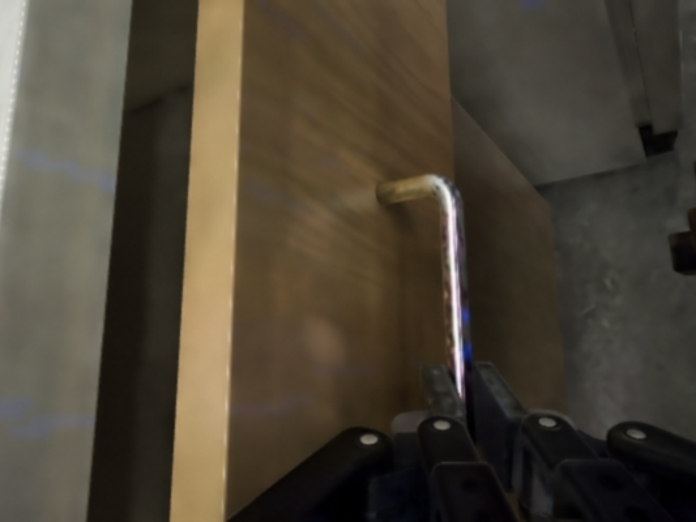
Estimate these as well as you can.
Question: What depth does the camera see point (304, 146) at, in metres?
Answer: In this image, the depth of point (304, 146) is roughly 0.152 m.

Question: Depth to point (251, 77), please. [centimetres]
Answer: From the lens, point (251, 77) is about 13.5 cm away.

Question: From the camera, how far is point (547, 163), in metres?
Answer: Point (547, 163) appears at a camera distance of 0.805 m.

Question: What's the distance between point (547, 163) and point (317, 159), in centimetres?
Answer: Point (547, 163) and point (317, 159) sit about 73.8 cm from each other.

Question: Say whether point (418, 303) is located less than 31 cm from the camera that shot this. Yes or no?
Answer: yes

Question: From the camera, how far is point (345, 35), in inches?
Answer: The camera is separated from point (345, 35) by 7.1 in.

